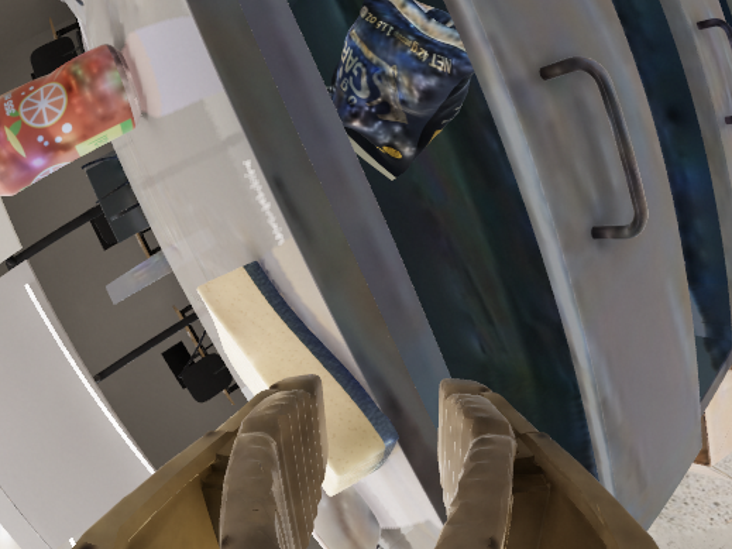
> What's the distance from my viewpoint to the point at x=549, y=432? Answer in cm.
39.0cm
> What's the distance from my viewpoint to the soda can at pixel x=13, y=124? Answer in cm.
22.1cm
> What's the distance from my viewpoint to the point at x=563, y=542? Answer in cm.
6.9cm
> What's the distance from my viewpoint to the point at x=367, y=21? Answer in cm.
31.4cm
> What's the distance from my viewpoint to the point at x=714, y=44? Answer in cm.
31.6cm
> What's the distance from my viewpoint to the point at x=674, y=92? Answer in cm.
41.3cm
